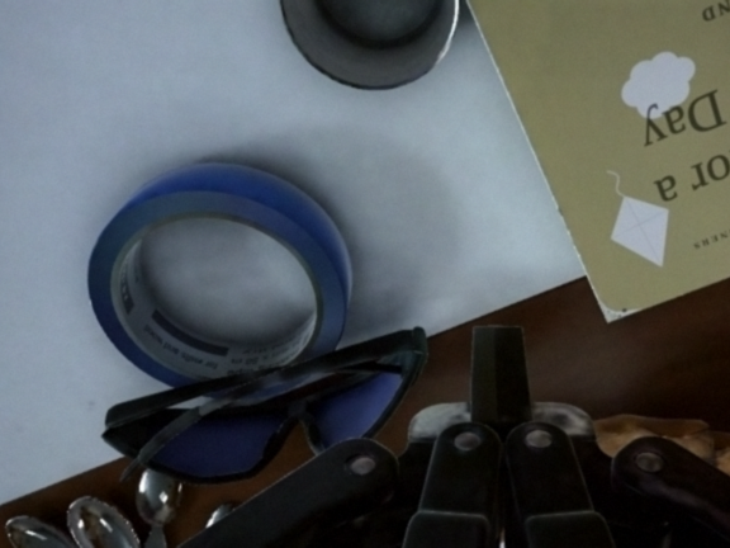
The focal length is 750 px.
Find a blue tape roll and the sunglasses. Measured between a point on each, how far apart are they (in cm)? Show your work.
Blue tape roll: pixel (121, 320), depth ~ 28.3 cm
Sunglasses: pixel (217, 445), depth ~ 32.4 cm
Difference in the image plane ~ 6.1 cm
Depth difference = 32.4 - 28.3 = 4.1 cm
Total distance = sqrt(difference in the image plane**2 + depth difference**2) = sqrt(6.1**2 + 4.1**2) = 7.3 cm
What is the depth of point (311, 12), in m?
0.243
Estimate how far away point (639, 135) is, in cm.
24.3
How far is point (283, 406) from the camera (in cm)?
33.6
